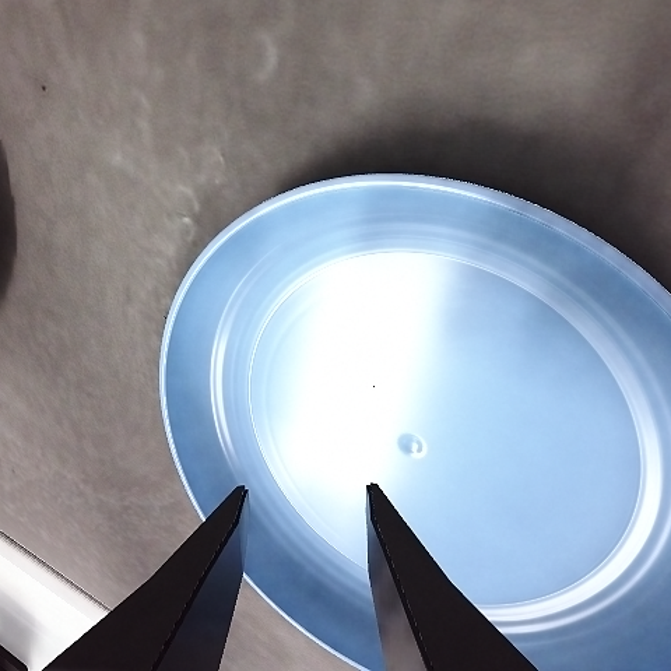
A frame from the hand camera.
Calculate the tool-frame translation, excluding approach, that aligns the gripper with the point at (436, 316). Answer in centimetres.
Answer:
Go 4.0cm right and 3.1cm up.
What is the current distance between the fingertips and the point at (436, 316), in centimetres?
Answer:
7.2cm, roughly.
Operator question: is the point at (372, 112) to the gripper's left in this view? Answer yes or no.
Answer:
No
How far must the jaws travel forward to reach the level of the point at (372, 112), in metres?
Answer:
Around 0.068m forward.
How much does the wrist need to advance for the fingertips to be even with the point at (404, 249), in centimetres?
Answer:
Approximately 5.6cm.
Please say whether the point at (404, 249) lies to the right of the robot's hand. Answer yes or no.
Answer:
Yes
